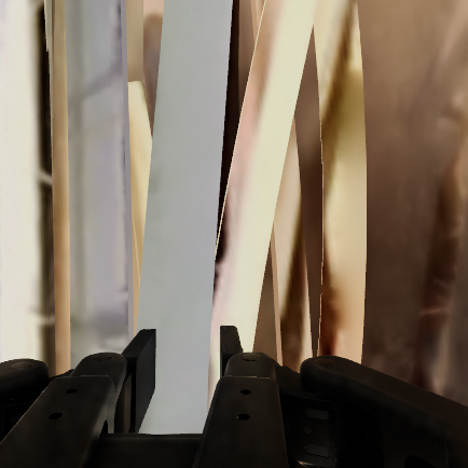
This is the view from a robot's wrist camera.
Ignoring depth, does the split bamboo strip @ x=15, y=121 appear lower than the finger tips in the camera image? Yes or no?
No.
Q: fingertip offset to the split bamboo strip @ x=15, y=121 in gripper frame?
8.6 centimetres left, 10.1 centimetres up and 2.5 centimetres forward to get there.
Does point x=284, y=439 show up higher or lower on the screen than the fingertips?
In the photo, point x=284, y=439 appears lower than the fingertips.
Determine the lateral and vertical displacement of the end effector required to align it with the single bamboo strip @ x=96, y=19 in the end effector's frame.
Move 4.6 centimetres left and 14.8 centimetres up to align with the single bamboo strip @ x=96, y=19.
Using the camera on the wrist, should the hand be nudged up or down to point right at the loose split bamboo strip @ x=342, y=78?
Up.
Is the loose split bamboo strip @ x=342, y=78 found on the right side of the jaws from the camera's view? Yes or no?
yes
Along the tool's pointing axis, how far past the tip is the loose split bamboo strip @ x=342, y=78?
2.0 centimetres.
